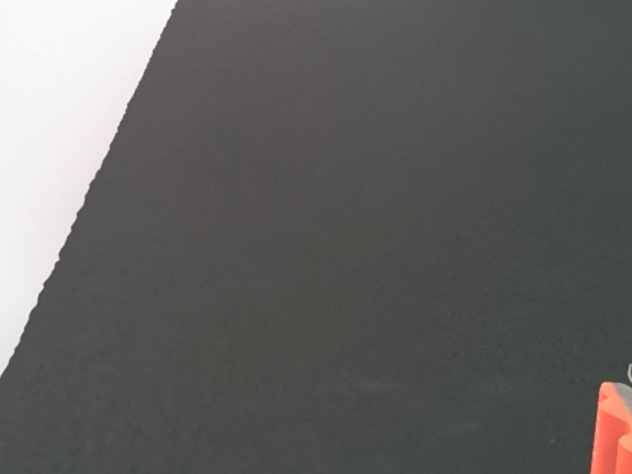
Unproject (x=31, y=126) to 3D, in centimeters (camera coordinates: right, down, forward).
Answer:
(-21.8, -8.5, 75.3)

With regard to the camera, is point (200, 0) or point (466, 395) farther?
point (200, 0)

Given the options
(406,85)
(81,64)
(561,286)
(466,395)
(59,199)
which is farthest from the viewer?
(81,64)

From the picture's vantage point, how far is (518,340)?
0.48 metres

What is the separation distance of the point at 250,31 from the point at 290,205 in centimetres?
31.4

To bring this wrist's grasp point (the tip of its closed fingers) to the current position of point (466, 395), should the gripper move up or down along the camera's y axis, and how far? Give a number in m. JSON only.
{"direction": "down", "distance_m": 0.050}

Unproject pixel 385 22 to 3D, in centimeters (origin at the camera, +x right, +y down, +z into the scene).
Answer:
(6.0, -18.6, 86.2)

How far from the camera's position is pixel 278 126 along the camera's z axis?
69.6 centimetres

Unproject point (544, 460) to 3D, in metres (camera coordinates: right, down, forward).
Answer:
(0.093, 0.091, 0.409)

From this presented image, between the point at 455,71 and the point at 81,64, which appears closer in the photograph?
the point at 455,71

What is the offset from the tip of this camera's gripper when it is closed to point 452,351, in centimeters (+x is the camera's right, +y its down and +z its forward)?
(7.2, 3.3, 36.8)

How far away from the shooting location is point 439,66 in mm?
770

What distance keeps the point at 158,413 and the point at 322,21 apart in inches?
20.17

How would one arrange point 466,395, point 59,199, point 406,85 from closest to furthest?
1. point 466,395
2. point 59,199
3. point 406,85

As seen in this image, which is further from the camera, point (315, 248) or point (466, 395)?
point (315, 248)

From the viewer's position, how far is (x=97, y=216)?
60.2 cm

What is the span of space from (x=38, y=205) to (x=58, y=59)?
0.883 feet

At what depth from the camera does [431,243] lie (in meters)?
0.55

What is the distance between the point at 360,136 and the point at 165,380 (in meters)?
0.27

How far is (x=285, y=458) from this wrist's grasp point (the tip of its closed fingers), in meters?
0.32

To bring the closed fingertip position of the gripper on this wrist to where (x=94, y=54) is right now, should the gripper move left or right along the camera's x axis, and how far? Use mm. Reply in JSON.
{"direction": "left", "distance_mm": 190}

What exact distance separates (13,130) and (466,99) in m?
0.34

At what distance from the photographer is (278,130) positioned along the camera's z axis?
2.267ft

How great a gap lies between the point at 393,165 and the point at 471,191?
0.06 metres

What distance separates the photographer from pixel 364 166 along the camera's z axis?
0.64m

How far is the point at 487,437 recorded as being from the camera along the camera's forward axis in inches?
16.60

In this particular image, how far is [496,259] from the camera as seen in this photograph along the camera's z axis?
53.6 centimetres
